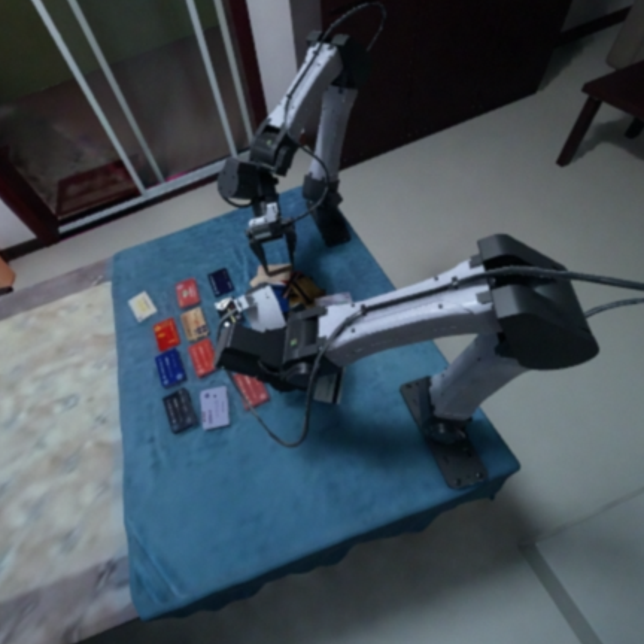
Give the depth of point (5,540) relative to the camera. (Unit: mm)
641

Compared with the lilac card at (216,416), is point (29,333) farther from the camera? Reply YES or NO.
YES

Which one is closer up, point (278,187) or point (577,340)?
point (577,340)

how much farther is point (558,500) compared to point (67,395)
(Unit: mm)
541

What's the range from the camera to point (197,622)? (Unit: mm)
1170

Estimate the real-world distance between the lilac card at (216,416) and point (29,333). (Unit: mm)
640

